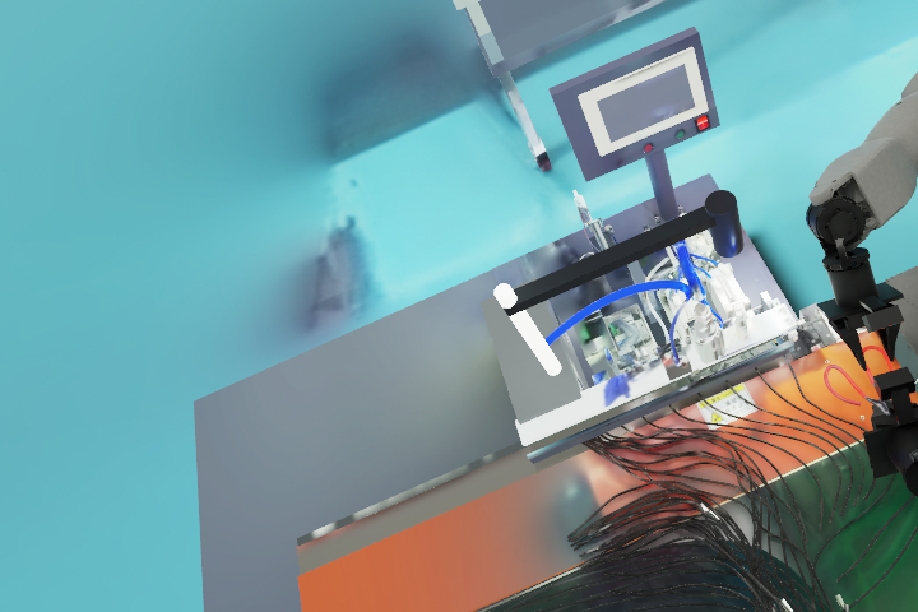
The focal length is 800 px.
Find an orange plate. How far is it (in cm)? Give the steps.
Position in the image: (496, 542)
Edges: (464, 503), (505, 597)
Size in pixels = √((505 − 464)² + (597 − 503)²) = 103 px
Physical size ≈ 15.6 cm
Depth = focal length × physical size ÷ size in pixels = 800 × 15.6 ÷ 103 = 121.2 cm
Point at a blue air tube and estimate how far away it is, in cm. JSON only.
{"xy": [578, 316], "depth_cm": 123.4}
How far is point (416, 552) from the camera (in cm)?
124.8
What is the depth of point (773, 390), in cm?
123.6
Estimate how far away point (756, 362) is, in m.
1.240
